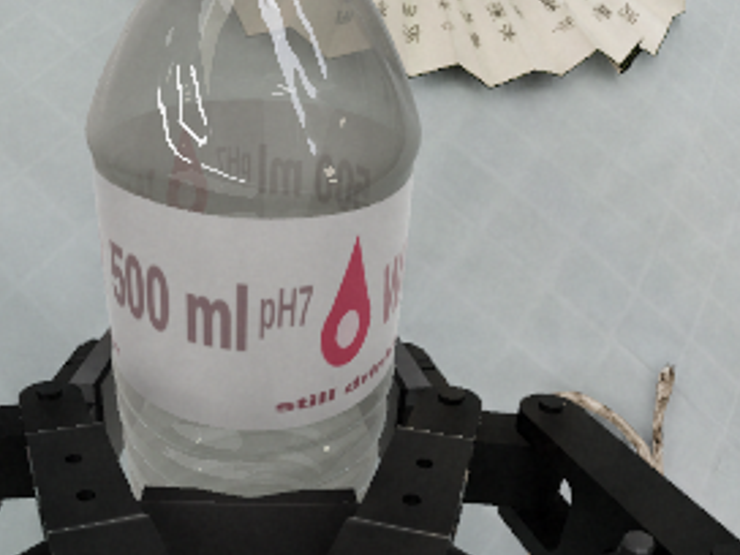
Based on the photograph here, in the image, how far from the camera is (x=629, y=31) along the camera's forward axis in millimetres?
413

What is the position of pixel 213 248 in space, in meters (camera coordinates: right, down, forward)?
(-0.021, -0.004, 0.085)

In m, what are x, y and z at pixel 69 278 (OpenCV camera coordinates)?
(-0.134, 0.002, 0.265)

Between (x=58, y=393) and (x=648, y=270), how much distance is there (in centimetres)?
33.4

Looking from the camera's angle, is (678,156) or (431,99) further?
(678,156)

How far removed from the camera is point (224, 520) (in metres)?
0.080

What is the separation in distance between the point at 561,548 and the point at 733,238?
364 mm

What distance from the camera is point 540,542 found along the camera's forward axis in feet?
0.349

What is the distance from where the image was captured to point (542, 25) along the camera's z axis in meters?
0.404

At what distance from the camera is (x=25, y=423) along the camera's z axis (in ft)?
0.307

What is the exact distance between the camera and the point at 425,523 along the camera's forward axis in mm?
74

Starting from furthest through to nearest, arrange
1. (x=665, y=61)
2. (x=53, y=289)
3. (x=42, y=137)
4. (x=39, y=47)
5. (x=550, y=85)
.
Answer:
(x=665, y=61) → (x=550, y=85) → (x=39, y=47) → (x=42, y=137) → (x=53, y=289)

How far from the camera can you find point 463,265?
32.1 centimetres

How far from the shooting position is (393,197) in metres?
0.096

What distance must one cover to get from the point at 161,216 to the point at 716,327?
361 millimetres

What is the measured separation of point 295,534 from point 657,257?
337 mm

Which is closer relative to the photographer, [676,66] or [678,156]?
[678,156]

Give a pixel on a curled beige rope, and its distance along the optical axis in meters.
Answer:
(624, 425), 0.302 meters
